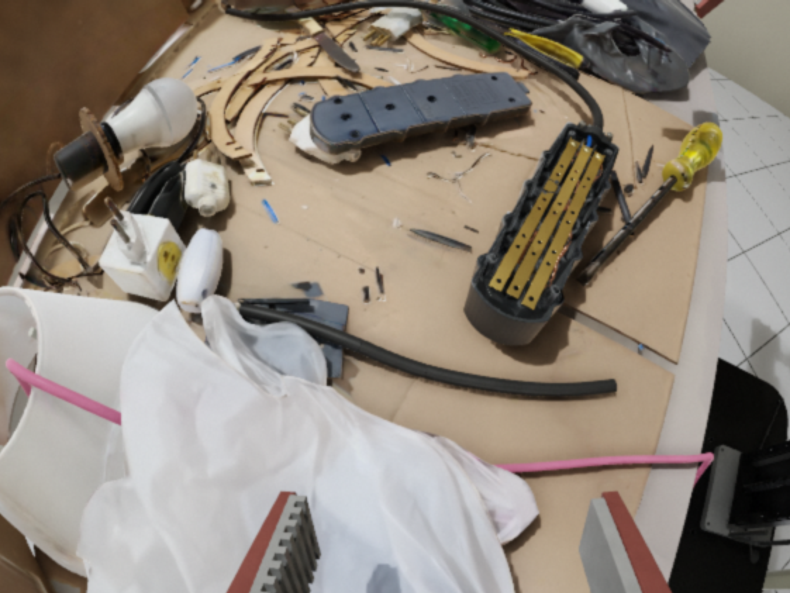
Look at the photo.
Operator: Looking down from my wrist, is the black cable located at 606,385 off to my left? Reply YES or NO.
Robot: NO
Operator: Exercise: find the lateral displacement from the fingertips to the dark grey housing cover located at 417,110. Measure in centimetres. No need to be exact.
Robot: left: 2 centimetres
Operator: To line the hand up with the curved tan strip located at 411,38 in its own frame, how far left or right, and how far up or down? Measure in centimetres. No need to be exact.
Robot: left: 4 centimetres, up: 21 centimetres
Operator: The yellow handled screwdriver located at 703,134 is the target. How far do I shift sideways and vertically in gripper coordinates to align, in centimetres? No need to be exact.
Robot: right: 23 centimetres, up: 13 centimetres
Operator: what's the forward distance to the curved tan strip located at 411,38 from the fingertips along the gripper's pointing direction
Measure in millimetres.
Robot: around 377 millimetres
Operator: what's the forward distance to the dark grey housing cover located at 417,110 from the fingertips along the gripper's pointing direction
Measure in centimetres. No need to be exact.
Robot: around 26 centimetres
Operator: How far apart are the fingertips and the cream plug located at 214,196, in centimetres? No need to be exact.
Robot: around 26 centimetres
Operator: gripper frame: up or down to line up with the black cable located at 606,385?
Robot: down
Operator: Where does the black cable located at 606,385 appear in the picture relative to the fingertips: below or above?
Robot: above
